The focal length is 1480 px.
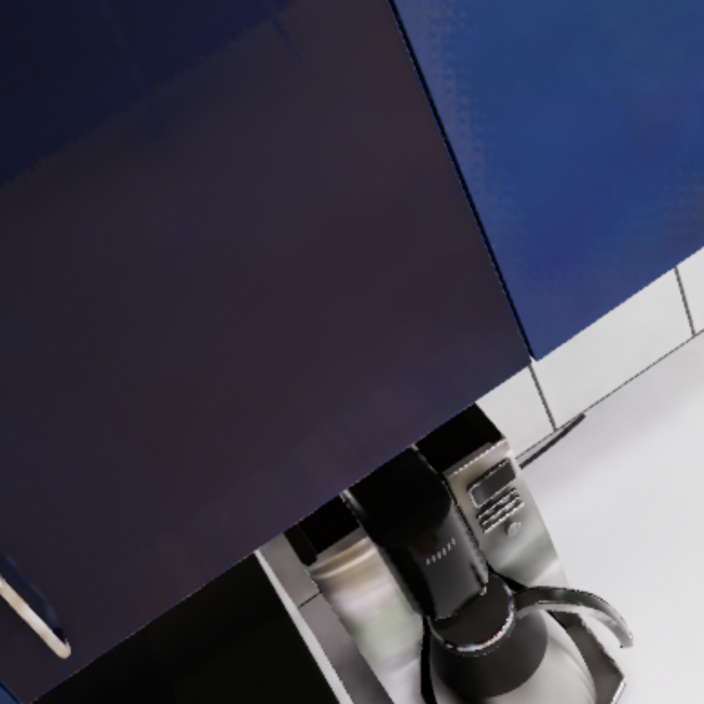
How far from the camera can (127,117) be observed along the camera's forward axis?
31.94 inches

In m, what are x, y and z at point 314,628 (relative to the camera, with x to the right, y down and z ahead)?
(-0.043, 0.314, 1.701)

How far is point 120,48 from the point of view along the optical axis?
785mm

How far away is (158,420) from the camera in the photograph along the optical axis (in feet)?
3.116

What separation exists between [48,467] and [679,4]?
50.0cm

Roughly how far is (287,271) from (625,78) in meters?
0.257

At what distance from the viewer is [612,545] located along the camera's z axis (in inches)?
64.64

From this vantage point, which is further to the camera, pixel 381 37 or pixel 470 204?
pixel 470 204

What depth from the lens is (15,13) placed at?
74.5cm

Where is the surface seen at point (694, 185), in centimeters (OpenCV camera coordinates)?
(24.3, -11.8, 106.2)

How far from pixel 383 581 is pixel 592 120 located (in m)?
0.529

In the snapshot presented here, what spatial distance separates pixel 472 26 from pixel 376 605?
639mm

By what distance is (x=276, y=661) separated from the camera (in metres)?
1.292

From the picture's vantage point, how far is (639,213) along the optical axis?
105.0 cm

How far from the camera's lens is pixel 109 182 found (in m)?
0.830
